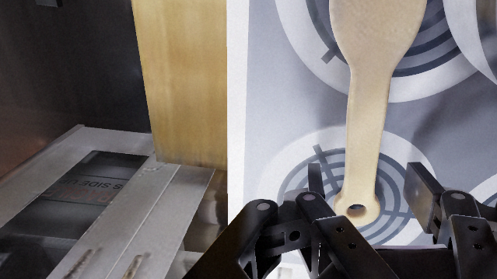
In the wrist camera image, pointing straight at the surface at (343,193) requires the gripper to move down.
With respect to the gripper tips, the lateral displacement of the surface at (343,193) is 0.008 metres to the left.
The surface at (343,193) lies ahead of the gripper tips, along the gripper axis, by 0.005 metres.
